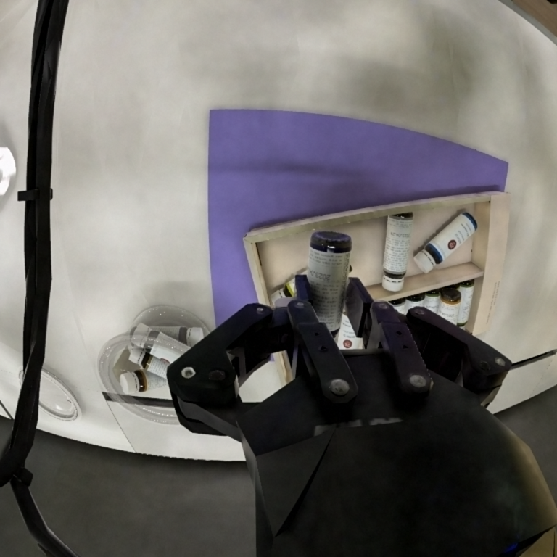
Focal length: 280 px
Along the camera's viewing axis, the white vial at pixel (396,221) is 9 in out.
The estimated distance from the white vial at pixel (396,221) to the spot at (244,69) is 7 in.
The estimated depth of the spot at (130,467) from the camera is 15 in.
